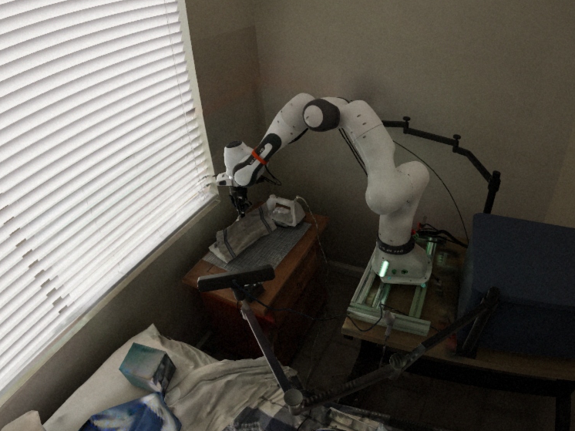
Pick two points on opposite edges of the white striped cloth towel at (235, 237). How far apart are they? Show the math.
True size: about 32.1 cm
Edge pixels: (213, 253), (268, 214)
Size in the image = sqrt((268 - 213)^2 + (253 - 214)^2) = 67 px
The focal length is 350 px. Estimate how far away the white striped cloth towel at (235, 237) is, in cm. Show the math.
Distance = focal length * true size / size in the image = 350 * 32.1 / 67 = 167.7 cm
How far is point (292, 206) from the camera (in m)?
1.645
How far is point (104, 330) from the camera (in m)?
1.172
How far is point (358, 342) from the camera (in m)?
1.774
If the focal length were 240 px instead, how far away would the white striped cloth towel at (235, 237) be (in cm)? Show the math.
Distance = focal length * true size / size in the image = 240 * 32.1 / 67 = 115.0 cm
